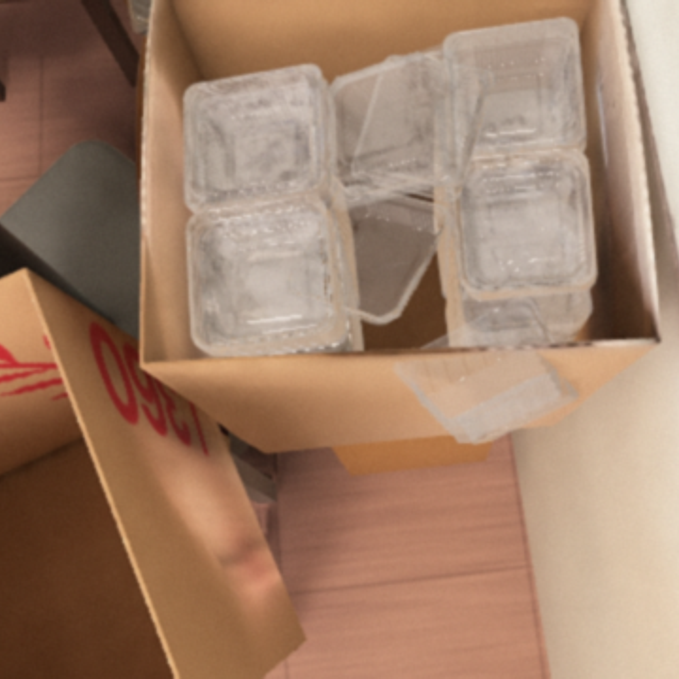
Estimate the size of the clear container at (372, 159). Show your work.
Actual size ≈ 9.1 cm
Edge pixels: (389, 60), (400, 196)
Size in the image = √((400 − 389)² + (196 − 60)²) = 136 px
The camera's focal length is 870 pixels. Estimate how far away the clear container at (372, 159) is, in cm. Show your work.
Depth = focal length × actual size / size in the image = 870 × 9.1 / 136 = 58.2 cm
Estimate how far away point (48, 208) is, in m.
1.52
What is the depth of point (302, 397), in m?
0.64
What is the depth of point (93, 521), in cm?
87.1
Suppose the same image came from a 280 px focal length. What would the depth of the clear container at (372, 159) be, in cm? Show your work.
Depth = focal length × actual size / size in the image = 280 × 9.1 / 136 = 18.7 cm
